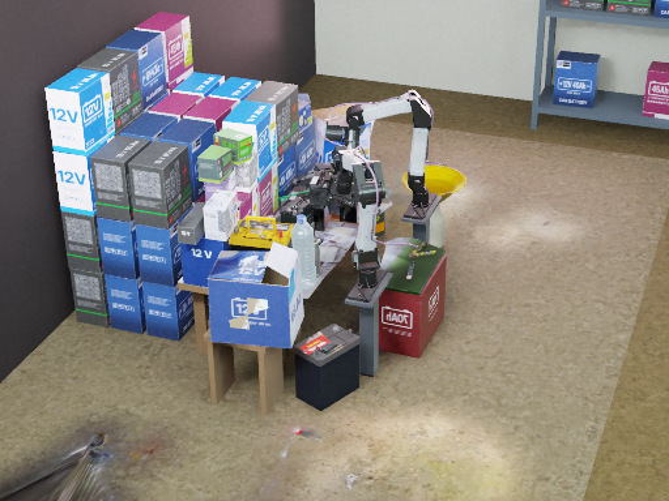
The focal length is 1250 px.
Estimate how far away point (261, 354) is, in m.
4.104
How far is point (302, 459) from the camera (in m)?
4.022
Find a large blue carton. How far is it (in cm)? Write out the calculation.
Location: (260, 292)
Opposite edges: (253, 251), (258, 345)
Apparent size = √((258 - 253)² + (345 - 251)²) = 94 px
True size ≈ 31.0 cm
Distance from the camera = focal length × true size / apparent size = 1250 × 31.0 / 94 = 412.2 cm
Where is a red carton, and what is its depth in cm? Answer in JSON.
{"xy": [396, 328], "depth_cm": 448.7}
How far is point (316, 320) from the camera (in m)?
4.746
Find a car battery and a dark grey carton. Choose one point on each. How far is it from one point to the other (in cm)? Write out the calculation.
Car battery: at (327, 351), depth ≈ 418.0 cm
Dark grey carton: at (285, 103), depth ≈ 459.4 cm
Difference across the image ≈ 89.4 cm
Depth difference = 459.4 - 418.0 = 41.4 cm
Distance = √(difference across the image² + depth difference²) = √(89.4² + 41.4²) = 98.5 cm
